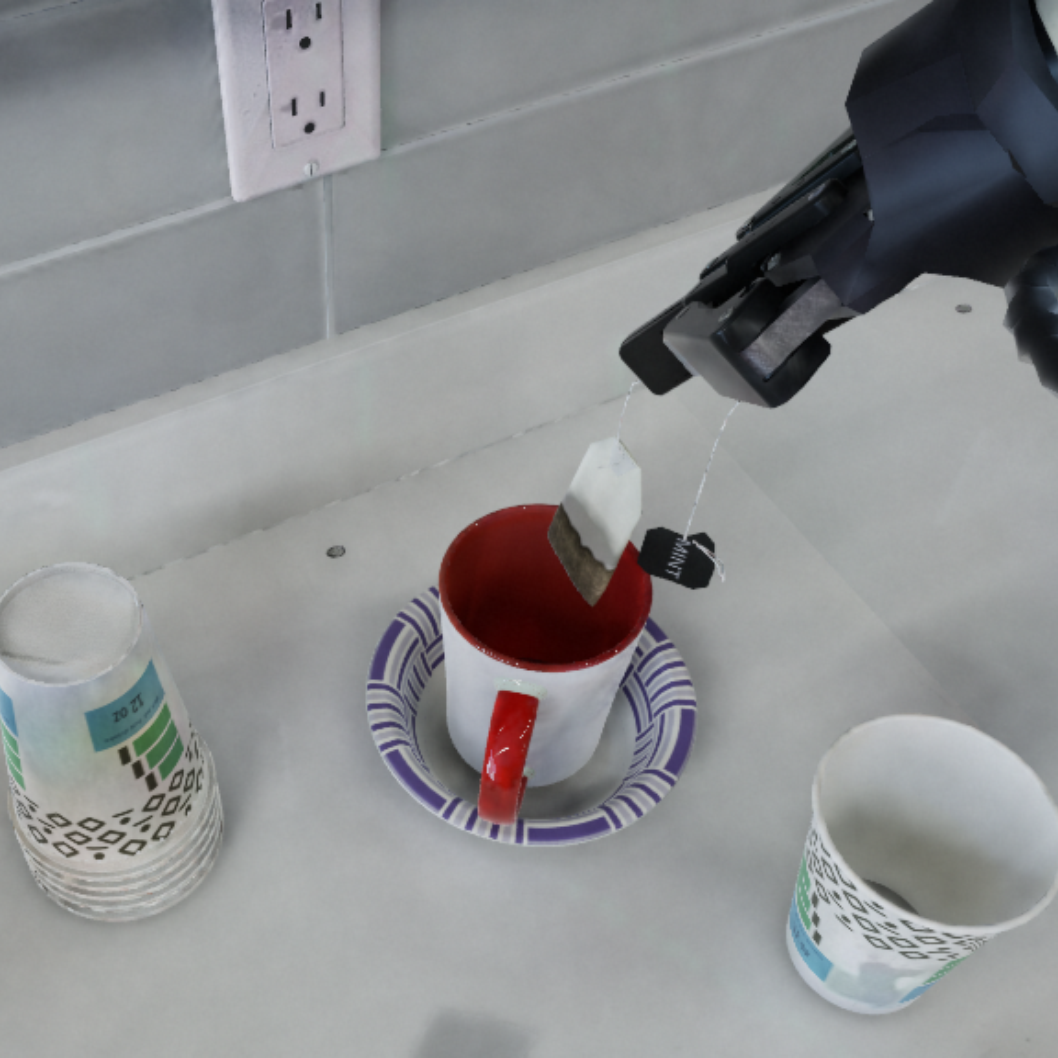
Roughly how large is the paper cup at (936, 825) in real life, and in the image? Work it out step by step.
Physical span: about 12.2 cm
Edge pixels: (786, 931), (1026, 763)
Apparent span = sqrt((1026 - 786)^2 + (931 - 763)^2) = 293 px
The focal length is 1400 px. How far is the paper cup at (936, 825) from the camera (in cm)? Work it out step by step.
Distance = focal length * physical span / apparent span = 1400 * 12.2 / 293 = 58.3 cm
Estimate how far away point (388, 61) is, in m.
0.595
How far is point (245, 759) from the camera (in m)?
0.664
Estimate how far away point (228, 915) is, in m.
0.613
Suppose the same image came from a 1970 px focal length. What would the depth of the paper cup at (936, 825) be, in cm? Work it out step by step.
Distance = focal length * physical span / apparent span = 1970 * 12.2 / 293 = 82.0 cm
